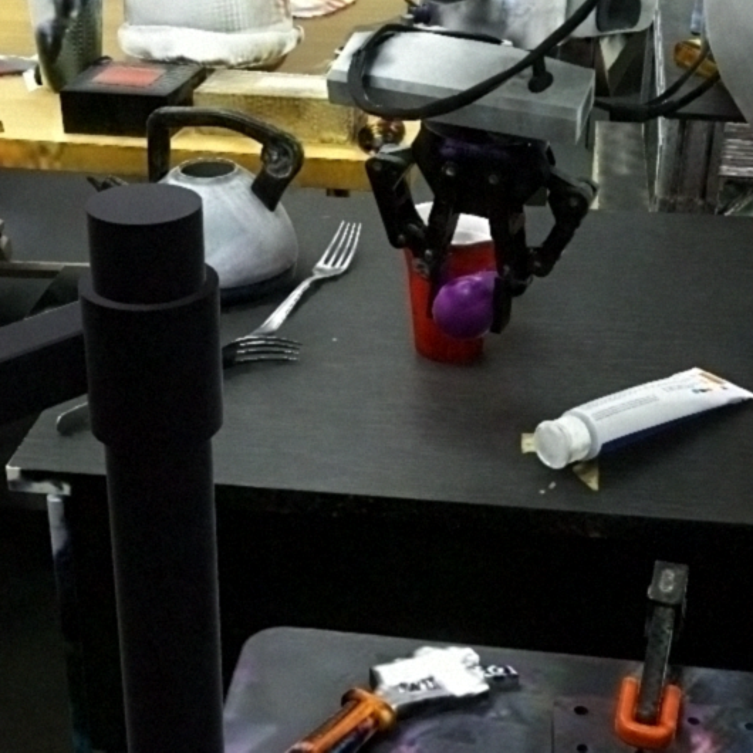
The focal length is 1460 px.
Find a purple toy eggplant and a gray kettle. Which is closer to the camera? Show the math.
Purple toy eggplant: at (469, 301), depth ~ 87.1 cm
Gray kettle: at (249, 253), depth ~ 111.2 cm
Comparison: 87.1 < 111.2
Answer: purple toy eggplant
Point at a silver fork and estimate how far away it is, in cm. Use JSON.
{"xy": [277, 321], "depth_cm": 110.2}
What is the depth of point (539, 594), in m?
0.90
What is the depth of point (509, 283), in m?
0.87
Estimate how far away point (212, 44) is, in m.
1.47
